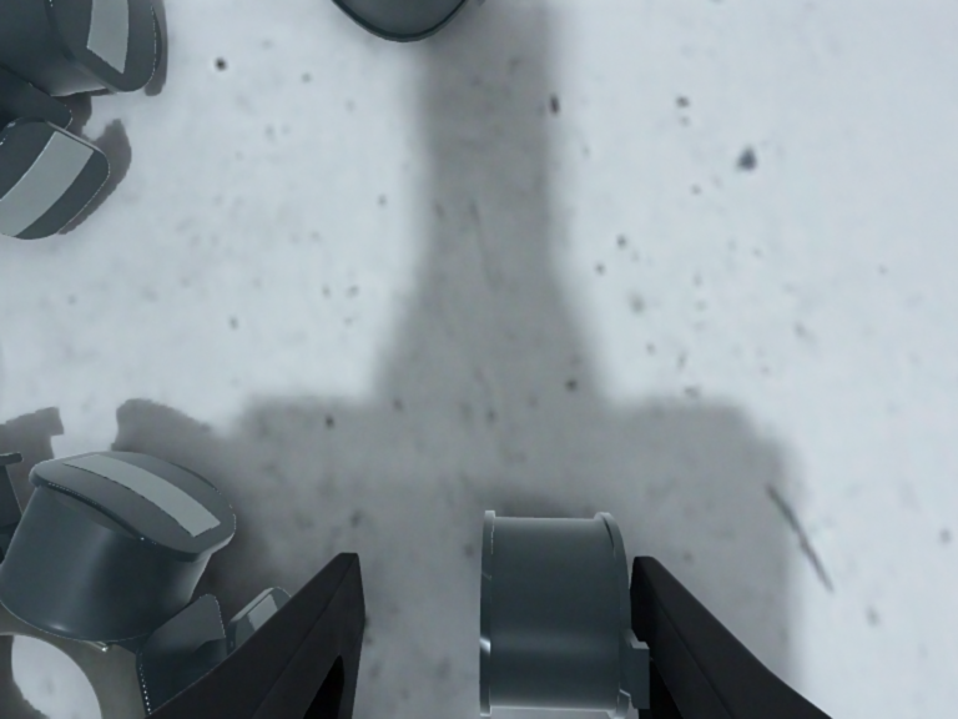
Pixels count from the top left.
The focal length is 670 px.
The horizontal offset in the image from the tool tip to point (124,3) is 0.066 meters left.
The horizontal offset in the image from the tool tip to point (3,122) is 0.083 meters left.
The horizontal offset in the image from the tool tip to point (49,16) is 0.069 meters left.
